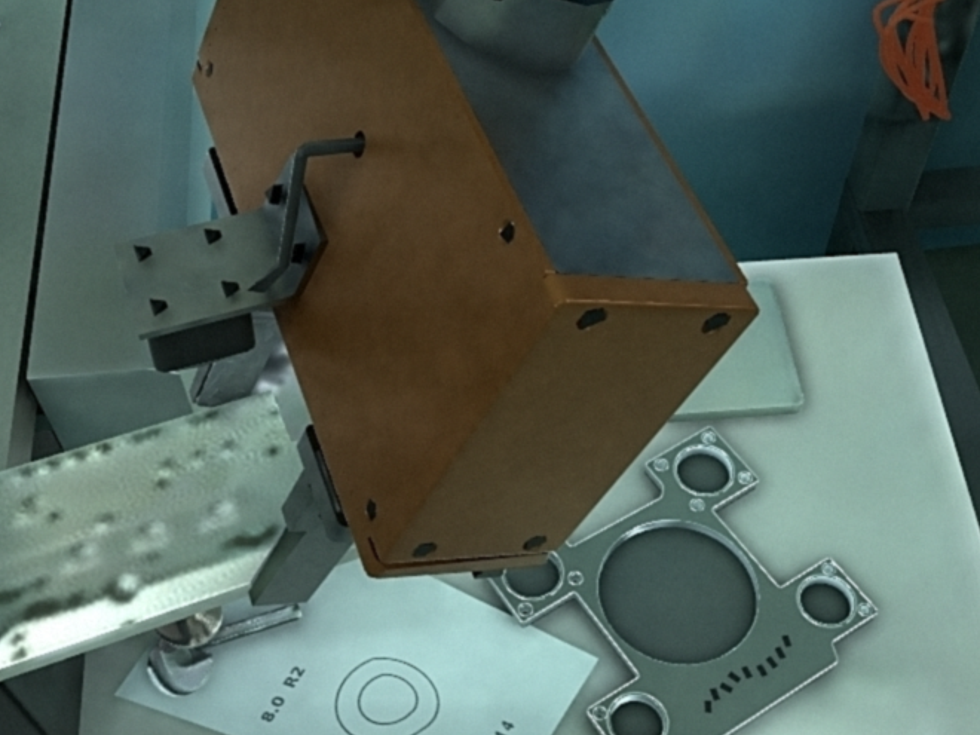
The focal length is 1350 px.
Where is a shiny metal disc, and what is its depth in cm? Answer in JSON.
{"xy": [178, 671], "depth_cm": 68.7}
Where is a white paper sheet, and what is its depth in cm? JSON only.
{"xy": [468, 731], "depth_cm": 66.5}
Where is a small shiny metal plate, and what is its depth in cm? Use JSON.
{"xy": [171, 508], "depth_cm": 37.2}
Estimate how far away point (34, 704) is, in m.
0.611
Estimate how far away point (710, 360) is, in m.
0.241
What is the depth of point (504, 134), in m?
0.236
